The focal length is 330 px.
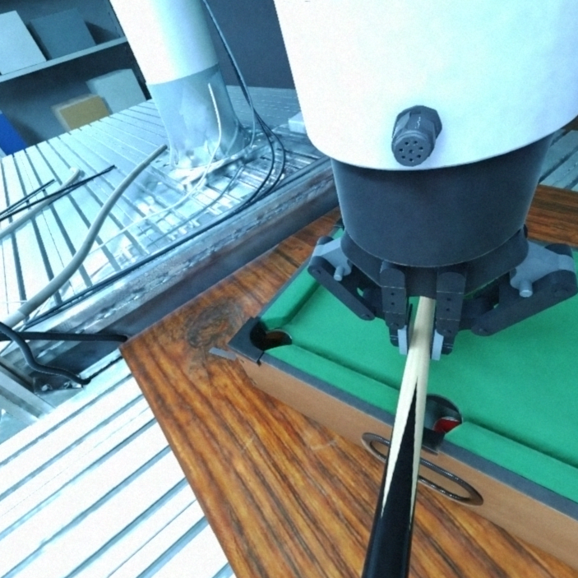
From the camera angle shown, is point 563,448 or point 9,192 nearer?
point 563,448

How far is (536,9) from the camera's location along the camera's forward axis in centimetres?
6.1

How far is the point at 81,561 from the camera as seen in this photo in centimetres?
26.9

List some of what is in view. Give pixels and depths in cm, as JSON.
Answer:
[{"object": "grey hose", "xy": [67, 276], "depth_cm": 40.7}]

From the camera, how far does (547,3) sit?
0.061 m

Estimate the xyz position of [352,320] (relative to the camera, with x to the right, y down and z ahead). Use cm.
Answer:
(6.0, 3.0, 30.8)

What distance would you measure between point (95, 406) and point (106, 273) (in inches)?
6.78

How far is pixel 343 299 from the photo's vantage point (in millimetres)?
206

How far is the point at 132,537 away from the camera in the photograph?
27.4cm

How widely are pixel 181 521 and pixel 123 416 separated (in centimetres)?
13.9

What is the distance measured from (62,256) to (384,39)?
58.1 cm

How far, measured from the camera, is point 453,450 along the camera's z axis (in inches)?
7.81

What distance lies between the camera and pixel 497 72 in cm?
6.9

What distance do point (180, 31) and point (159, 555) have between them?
25.87 inches

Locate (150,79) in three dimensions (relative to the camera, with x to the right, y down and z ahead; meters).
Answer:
(-0.233, -0.351, 0.556)

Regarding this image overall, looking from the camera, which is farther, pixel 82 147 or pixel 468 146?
pixel 82 147

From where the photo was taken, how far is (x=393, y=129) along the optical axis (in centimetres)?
8.2

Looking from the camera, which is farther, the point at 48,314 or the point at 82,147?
the point at 82,147
